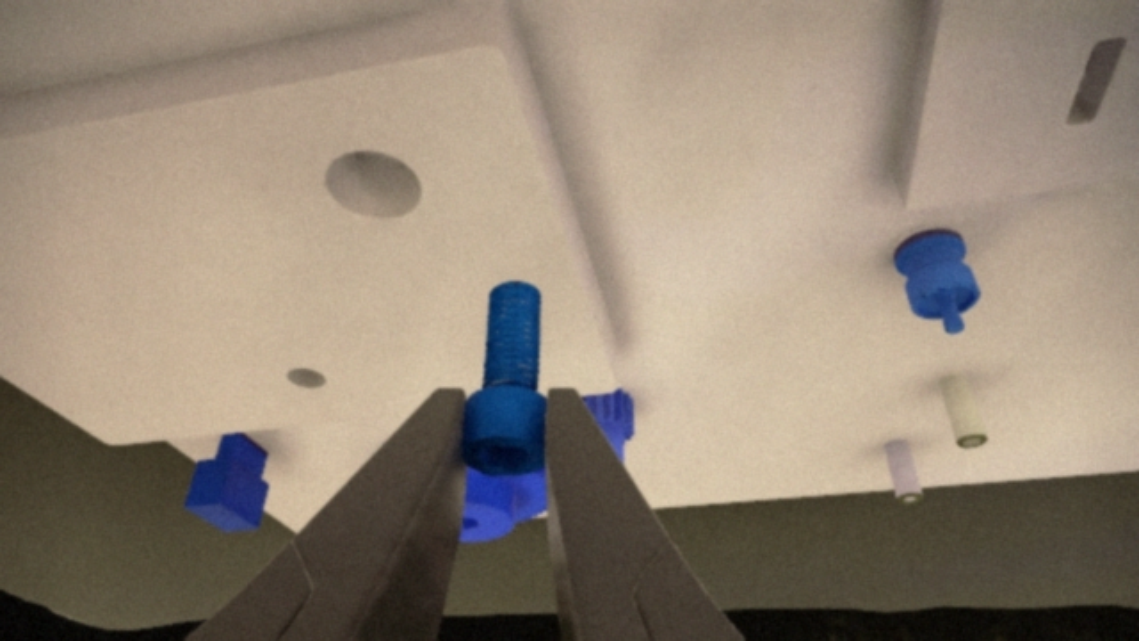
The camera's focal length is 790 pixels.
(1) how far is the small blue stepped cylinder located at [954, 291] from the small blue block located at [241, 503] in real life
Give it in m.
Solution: 0.206
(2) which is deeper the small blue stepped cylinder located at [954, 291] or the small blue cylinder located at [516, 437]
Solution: small blue stepped cylinder
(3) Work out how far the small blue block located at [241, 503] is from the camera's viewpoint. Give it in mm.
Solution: 242
